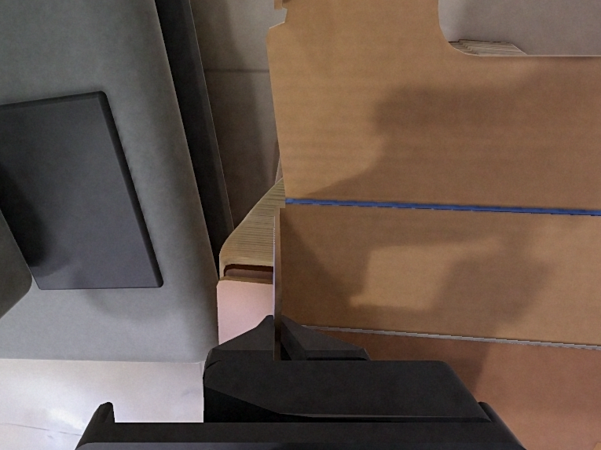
(1) How far does the camera sit from the point at 79,145?
Solution: 335 mm
(2) Who's closer to the camera, the point at 256,428 or the point at 566,143?
Solution: The point at 256,428
(3) need distance the point at 445,270 to the point at 349,423
Solution: 166 mm
(4) The point at 94,1 farther than the point at 445,270 by?
Solution: 45 mm
(5) Estimate the real-world distance between the point at 94,1 and the point at 79,145.
Solution: 116 mm
